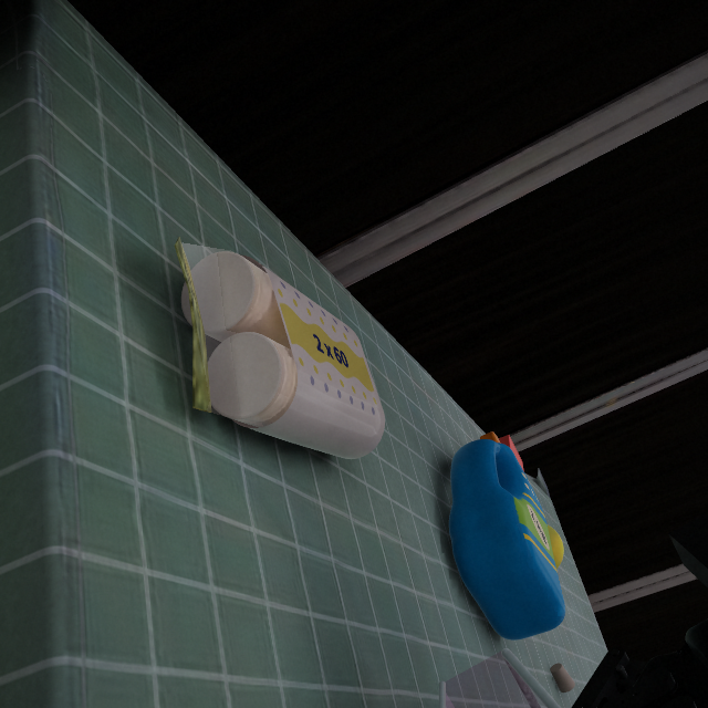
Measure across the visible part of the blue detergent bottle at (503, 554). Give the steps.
Actual size ≈ 19.9 cm
Edge pixels: (475, 440), (524, 638)
Apparent size = √((524 - 475)² + (638 - 440)²) = 204 px
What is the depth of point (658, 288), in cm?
146.5
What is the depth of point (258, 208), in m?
0.654
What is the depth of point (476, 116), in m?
0.934
